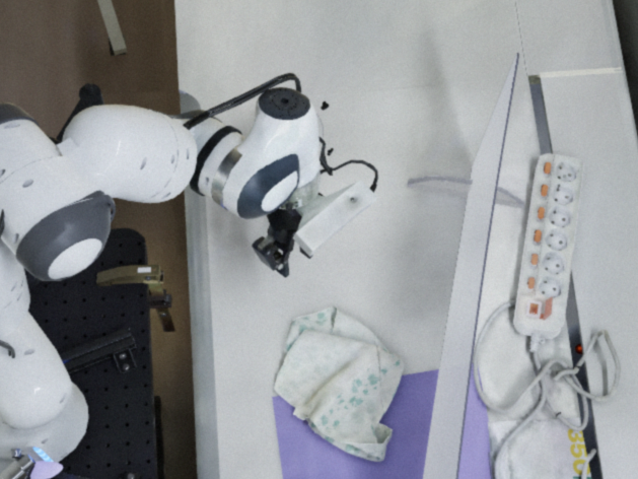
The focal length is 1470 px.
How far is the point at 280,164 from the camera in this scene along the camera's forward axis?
1938 mm

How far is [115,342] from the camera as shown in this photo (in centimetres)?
227.2

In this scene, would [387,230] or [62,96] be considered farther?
[62,96]

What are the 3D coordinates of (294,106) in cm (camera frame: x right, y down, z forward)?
(-3.2, -17.6, 194.5)

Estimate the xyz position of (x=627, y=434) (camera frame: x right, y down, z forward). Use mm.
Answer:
(473, 300, 2262)

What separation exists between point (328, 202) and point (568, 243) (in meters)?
0.483

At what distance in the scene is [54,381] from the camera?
1.842 meters

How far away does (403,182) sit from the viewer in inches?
95.93

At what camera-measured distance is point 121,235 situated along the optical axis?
2385 mm

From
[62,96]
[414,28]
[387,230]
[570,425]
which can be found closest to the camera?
[570,425]

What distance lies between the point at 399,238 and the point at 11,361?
0.775 meters

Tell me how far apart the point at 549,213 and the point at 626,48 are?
41.2cm

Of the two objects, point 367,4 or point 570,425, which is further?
point 367,4

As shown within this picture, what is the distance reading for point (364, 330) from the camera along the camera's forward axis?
7.593ft

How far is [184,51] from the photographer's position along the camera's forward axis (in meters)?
2.538

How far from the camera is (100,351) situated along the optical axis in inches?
88.81

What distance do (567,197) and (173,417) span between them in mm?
1033
